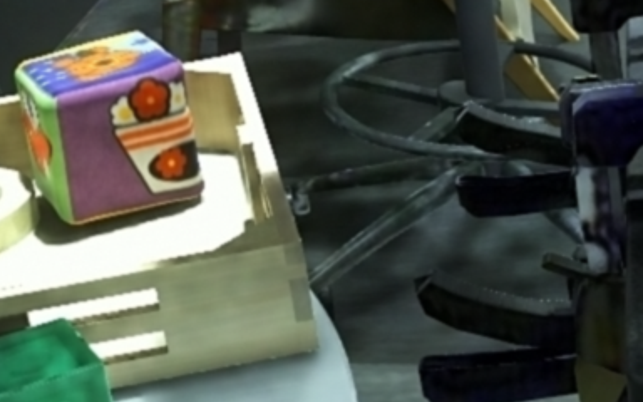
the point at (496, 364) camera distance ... 93 cm
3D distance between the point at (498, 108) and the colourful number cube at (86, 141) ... 168 cm
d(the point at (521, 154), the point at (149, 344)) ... 32 cm
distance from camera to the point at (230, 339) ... 84 cm
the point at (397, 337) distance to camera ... 256 cm
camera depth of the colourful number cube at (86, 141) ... 99 cm
